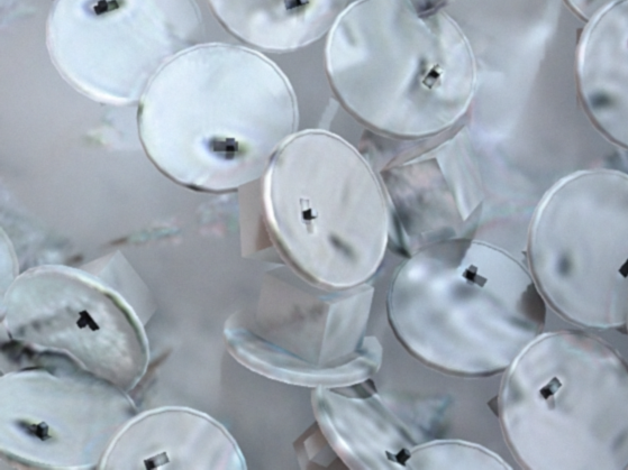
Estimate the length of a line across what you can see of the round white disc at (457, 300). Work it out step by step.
Physical span ~ 3.0 cm
Edge pixels: (413, 258), (513, 355)
Span in the image = sqrt((513 - 413)**2 + (355 - 258)**2) = 139 px
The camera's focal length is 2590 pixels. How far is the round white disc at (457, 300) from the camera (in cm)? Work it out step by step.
Distance from the camera = focal length * physical span / span in the image = 2590 * 3.0 / 139 = 55.9 cm
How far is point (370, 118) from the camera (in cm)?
52.5
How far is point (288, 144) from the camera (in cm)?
51.0
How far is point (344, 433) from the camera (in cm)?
50.6
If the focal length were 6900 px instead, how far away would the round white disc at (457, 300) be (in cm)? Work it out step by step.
Distance from the camera = focal length * physical span / span in the image = 6900 * 3.0 / 139 = 148.9 cm
